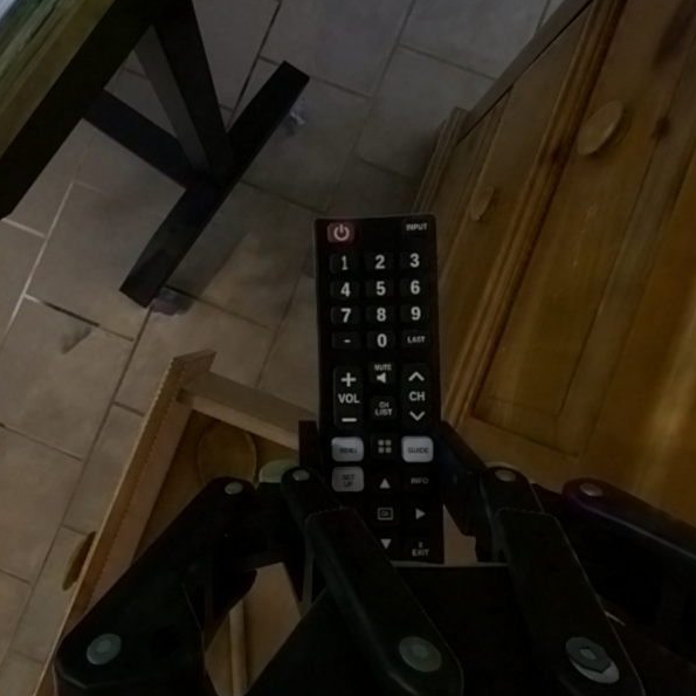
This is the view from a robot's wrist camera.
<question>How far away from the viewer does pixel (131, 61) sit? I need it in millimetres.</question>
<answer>954 millimetres.</answer>
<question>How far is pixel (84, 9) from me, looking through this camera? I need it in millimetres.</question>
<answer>277 millimetres.</answer>
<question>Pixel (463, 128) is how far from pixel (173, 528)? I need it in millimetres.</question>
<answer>1052 millimetres.</answer>
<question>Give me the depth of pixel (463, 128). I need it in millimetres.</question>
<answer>966 millimetres.</answer>
